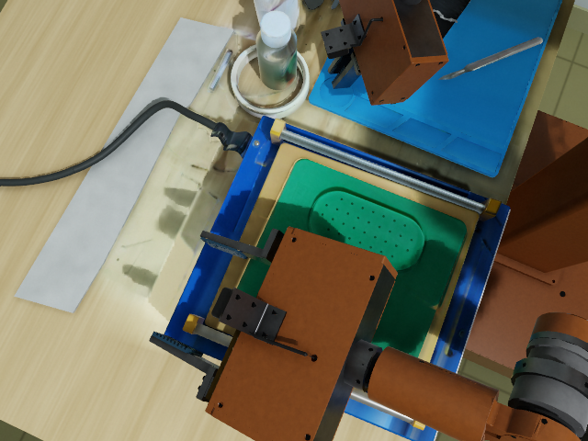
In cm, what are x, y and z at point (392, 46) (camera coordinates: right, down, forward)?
(9.7, -17.0, 52.2)

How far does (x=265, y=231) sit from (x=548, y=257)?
2.318ft

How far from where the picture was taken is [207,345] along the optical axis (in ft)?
1.751

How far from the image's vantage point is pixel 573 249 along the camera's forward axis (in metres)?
0.922

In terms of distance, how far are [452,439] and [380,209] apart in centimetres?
98.2

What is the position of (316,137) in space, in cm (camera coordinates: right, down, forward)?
(2.5, -9.1, 58.3)

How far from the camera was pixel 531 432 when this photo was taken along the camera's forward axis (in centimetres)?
31.7

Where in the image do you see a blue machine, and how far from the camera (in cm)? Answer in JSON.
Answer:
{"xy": [262, 192], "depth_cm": 54.4}

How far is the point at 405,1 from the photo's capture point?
513 millimetres

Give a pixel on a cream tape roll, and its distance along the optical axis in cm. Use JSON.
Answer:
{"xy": [243, 103], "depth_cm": 67.5}

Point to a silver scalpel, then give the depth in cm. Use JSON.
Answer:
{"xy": [490, 61], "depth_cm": 70.1}

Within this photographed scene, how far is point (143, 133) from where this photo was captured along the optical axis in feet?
2.239

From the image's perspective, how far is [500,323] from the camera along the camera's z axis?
1101mm

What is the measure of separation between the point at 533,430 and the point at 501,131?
0.452m

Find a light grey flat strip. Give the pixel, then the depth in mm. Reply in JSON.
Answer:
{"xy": [126, 169], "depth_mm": 672}

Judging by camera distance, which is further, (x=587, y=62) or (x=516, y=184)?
(x=587, y=62)

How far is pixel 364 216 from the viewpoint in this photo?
531mm

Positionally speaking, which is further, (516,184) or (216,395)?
(516,184)

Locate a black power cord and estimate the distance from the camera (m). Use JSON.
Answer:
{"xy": [142, 119], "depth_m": 0.665}

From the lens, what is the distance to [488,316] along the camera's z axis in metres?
1.105

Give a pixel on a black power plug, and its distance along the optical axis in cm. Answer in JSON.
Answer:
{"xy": [240, 141], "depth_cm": 60.4}

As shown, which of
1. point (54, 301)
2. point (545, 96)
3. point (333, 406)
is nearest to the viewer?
point (333, 406)

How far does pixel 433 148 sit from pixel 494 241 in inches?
6.58
